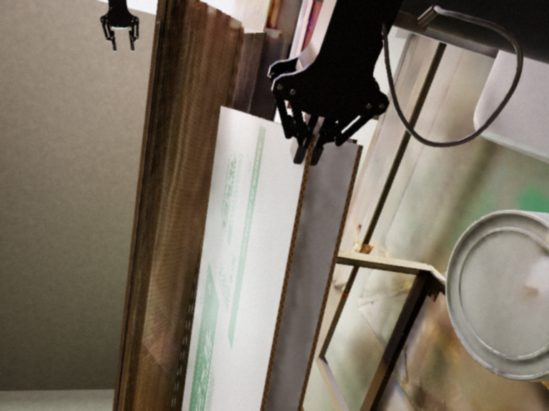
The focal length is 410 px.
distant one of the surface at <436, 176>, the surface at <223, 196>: surface at <436, 176>
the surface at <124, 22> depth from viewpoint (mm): 1014
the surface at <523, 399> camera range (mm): 924
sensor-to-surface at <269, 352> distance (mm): 376
